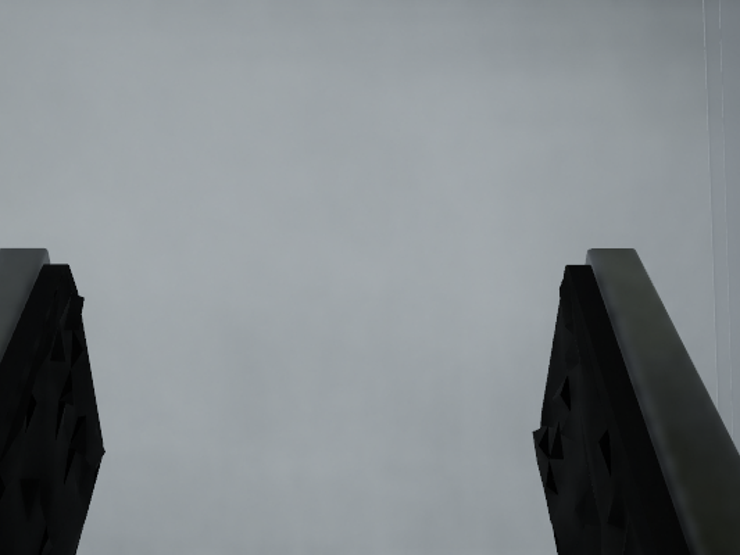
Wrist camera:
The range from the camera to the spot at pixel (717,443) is 7 centimetres.
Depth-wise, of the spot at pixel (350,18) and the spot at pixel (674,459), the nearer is the spot at pixel (674,459).
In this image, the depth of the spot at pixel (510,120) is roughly 18 centimetres.
